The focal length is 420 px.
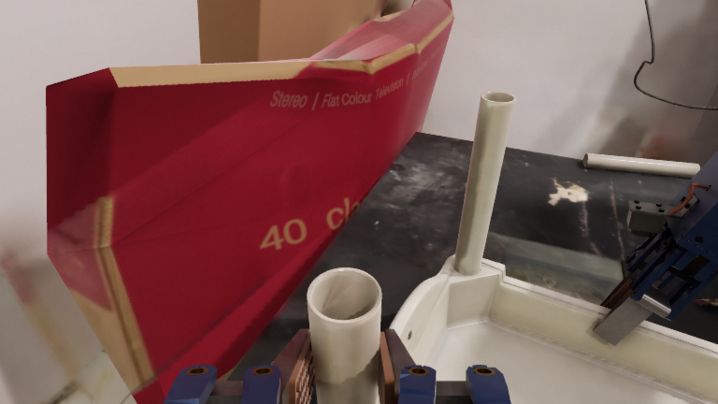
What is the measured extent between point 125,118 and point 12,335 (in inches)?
23.94

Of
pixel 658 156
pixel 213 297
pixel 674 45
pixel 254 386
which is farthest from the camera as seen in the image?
pixel 658 156

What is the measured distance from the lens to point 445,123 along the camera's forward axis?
134.5cm

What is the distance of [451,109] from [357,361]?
1.25 m

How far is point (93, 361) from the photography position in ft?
3.03

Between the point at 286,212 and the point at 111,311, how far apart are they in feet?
0.95

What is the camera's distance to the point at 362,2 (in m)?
1.01

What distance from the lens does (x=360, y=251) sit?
0.59 meters

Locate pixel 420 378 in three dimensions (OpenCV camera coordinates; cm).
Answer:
(1.6, 4.7, 11.2)

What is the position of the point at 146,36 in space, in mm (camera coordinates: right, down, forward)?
(-461, -358, 900)

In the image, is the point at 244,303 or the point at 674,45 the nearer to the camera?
the point at 244,303

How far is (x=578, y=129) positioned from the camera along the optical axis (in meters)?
1.21

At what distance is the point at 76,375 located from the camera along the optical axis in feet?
2.94

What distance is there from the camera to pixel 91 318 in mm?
599

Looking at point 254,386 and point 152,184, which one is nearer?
point 254,386

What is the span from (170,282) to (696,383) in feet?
2.08

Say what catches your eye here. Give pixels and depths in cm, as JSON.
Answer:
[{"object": "white hollow tube", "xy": [344, 315], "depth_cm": 17.1}, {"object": "white cylindrical tube", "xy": [687, 171], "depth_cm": 74.7}]

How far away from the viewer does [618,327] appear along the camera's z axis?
0.37 m
